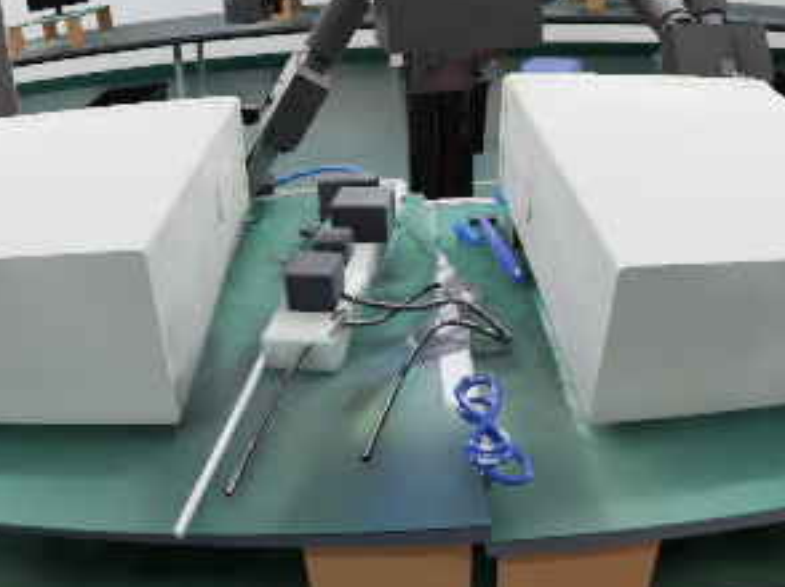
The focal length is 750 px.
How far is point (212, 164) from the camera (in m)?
0.66
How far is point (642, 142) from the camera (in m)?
0.60
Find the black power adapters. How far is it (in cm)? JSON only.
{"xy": [321, 281], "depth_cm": 58.7}
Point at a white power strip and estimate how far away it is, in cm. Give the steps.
Pixel: (335, 342)
Edges: (264, 331), (352, 338)
Size in the image = √((352 − 264)² + (338 − 331)²) = 88 px
True size ≈ 7.3 cm
Distance = focal length × true size ÷ size in the image = 750 × 7.3 ÷ 88 = 62.2 cm
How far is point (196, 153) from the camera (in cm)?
62.0
